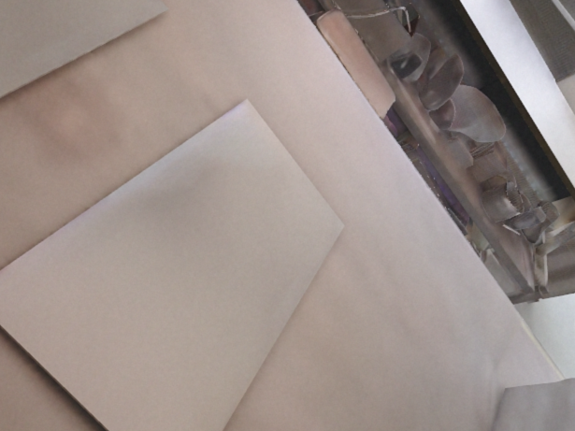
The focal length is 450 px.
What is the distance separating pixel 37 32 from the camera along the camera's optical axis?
0.32 m

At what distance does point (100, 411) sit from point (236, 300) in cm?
13.0

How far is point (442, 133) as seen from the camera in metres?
1.83

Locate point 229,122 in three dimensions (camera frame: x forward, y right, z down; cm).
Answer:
(43.7, -5.7, -9.1)

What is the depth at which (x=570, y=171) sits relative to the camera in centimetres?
162.1

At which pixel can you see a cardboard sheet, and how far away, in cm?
(134, 277), 31.0 cm

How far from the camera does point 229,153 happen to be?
1.381ft

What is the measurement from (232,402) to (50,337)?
135 millimetres

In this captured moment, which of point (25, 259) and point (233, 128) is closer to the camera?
point (25, 259)

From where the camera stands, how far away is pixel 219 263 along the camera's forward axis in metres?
0.36

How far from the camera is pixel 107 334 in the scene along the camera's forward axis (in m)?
0.28

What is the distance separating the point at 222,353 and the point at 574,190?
162.8cm

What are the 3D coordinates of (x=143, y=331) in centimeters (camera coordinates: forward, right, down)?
(30.0, -9.7, 7.8)

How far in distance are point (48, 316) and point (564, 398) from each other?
0.60 meters

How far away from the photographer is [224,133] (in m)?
0.43

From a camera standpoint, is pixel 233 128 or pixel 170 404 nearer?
pixel 170 404

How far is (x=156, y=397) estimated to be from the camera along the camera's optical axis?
29.0 centimetres

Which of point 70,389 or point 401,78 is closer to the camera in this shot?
point 70,389
